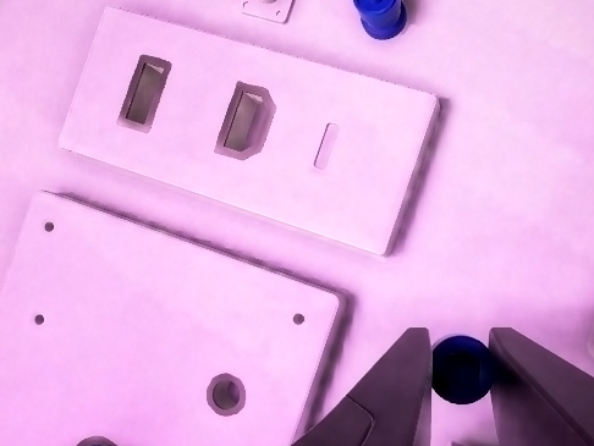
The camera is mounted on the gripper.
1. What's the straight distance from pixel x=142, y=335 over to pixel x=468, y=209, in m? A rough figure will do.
About 0.11m, straight-line.
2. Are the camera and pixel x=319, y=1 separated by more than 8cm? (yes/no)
Yes.
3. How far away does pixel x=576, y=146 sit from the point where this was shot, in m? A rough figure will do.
Pixel x=576, y=146 sits about 0.15m away.
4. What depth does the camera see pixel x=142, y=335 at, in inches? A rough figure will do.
7in.
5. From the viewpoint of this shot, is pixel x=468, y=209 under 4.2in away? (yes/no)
No.
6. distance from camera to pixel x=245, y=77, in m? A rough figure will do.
That's 0.18m.
